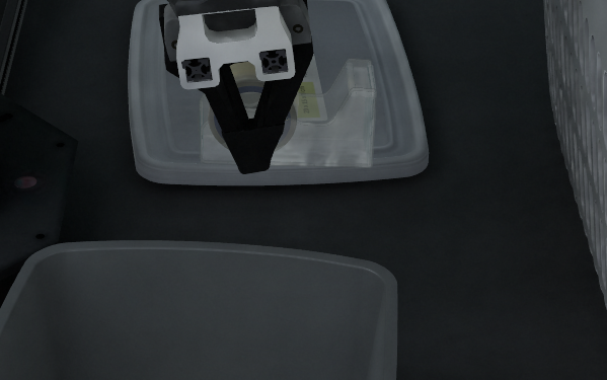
(1) Would you say the spot at (460,95) sits under 50 cm away from the camera? Return a boolean.
Solution: false
(2) Can you tell how far the spot at (116,30) is from the camera, in centimetres? Leave out the unit.
Solution: 104.8
(3) depth from camera for the spot at (9,282)
(in centimetres) Leave out the unit.
Solution: 83.6
